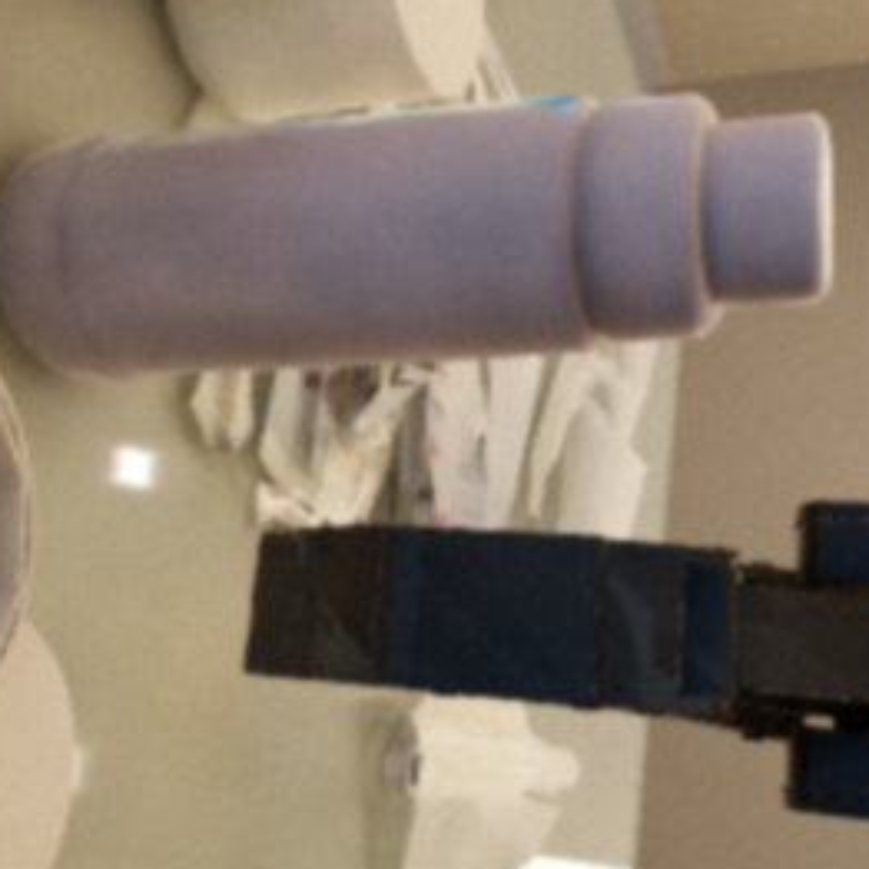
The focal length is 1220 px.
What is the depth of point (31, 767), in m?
0.341
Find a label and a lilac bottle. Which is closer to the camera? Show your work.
Label: at (588, 482), depth ≈ 91.7 cm
Lilac bottle: at (134, 230), depth ≈ 33.9 cm
Compare the depths: 33.9 < 91.7
Closer: lilac bottle
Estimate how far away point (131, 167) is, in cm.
34.7
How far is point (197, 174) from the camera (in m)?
0.336
